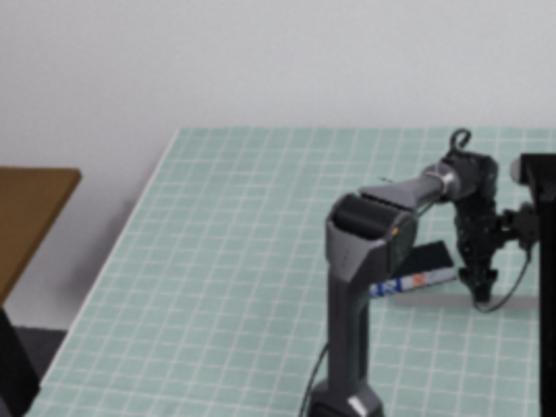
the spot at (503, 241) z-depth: 1.42 m
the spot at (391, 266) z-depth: 1.15 m
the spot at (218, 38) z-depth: 1.95 m
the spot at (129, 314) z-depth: 1.69 m
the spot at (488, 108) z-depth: 1.91 m
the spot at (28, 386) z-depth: 2.07 m
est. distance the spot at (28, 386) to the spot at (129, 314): 0.52 m
